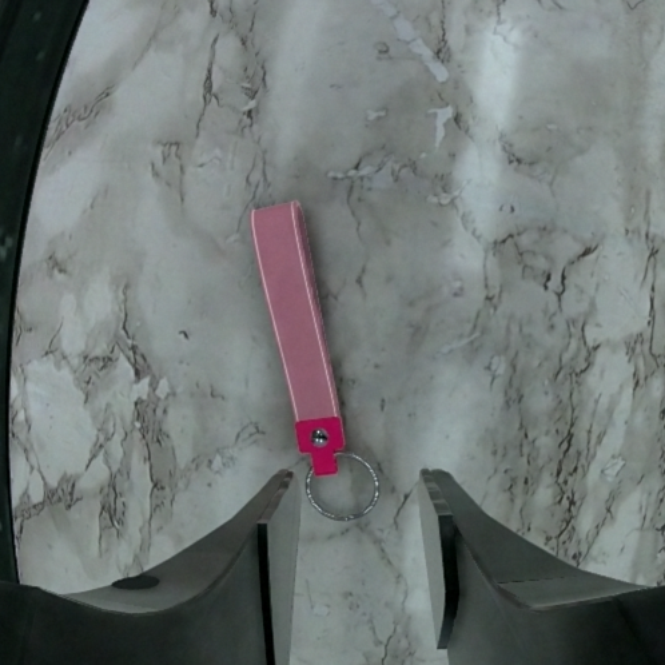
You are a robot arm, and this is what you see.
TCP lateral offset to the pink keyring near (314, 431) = 2.0cm left.
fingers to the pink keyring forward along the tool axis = 4.0cm.
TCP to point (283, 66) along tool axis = 14.0cm.
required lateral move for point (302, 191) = Left.
